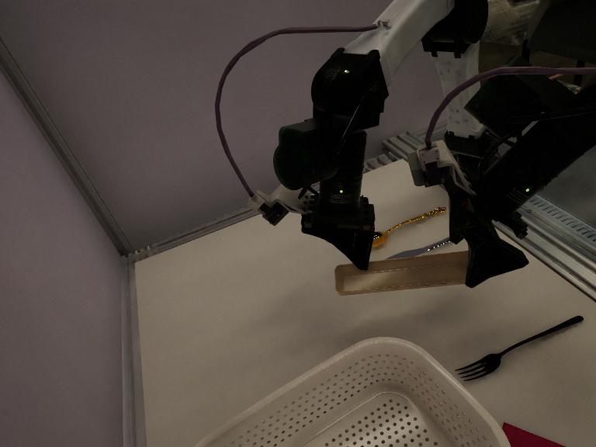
**Question:** Is the white plastic basket seen at (358, 351) or the gold utensil seen at (382, 238) the nearer one?
A. the gold utensil
B. the white plastic basket
**Answer:** B.

**Question:** Depth reading at the black fork seen at (489, 359)?
A. 59.5cm
B. 130.3cm
C. 27.2cm
**Answer:** A.

**Question:** What's the distance to the beige utensil tray seen at (348, 282) from the camera position?
A. 128.0cm
B. 62.5cm
C. 30.5cm
D. 14.9cm
**Answer:** B.

**Question:** How far is the spot at pixel (303, 408) from where the picture was taken?
A. 490.4cm
B. 114.2cm
C. 236.7cm
D. 55.1cm
**Answer:** D.

